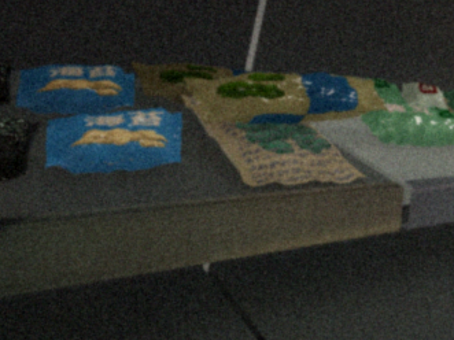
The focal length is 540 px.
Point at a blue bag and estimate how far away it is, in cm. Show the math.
Location: (99, 144)
Endpoints: (45, 147), (180, 136)
Size in pixels = √((180 - 45)² + (147 - 136)²) = 135 px
Real size ≈ 11.3 cm
Depth = focal length · real size / size in pixels = 540 · 11.3 / 135 = 45.2 cm
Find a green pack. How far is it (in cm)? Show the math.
Location: (453, 126)
Endpoints: (418, 104), (418, 146)
Size in pixels = 146 - 104 = 42 px
Real size ≈ 5.6 cm
Depth = focal length · real size / size in pixels = 540 · 5.6 / 42 = 72.0 cm
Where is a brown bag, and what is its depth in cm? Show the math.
Location: (220, 95)
Endpoints: (286, 74), (286, 124)
Size in pixels = 124 - 74 = 50 px
Real size ≈ 5.2 cm
Depth = focal length · real size / size in pixels = 540 · 5.2 / 50 = 56.2 cm
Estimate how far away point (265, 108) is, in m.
0.522
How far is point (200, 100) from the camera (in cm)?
50.2
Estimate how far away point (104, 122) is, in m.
0.431
